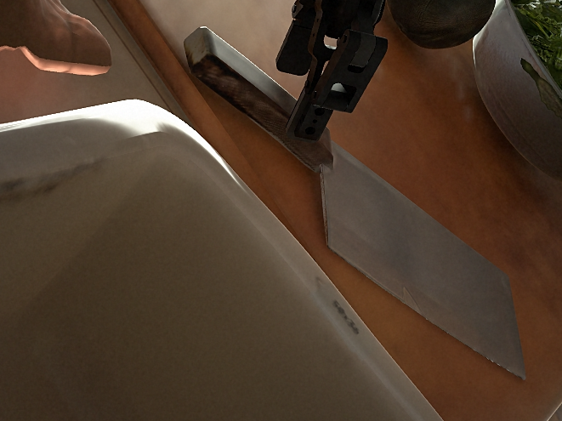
From the camera, the surface at (188,66) is more distant than the surface at (44,271) by 0.137 m.
Of the steel cleaver at (483,291) and the large round bowl at (550,145), the more distant from the viewpoint is the large round bowl.
The distance between the lens and the surface at (237,406) is 0.822 m.
The actual distance between the large round bowl at (550,145) and the steel cleaver at (483,291) is close to 0.299 m.
Depth-wise, of the surface at (209,405) and the surface at (348,169), the nearer is the surface at (209,405).
Of the surface at (502,420) and the surface at (93,306), the camera is farther from the surface at (502,420).
The distance from the surface at (93,306) to the surface at (209,405) is 0.086 m.
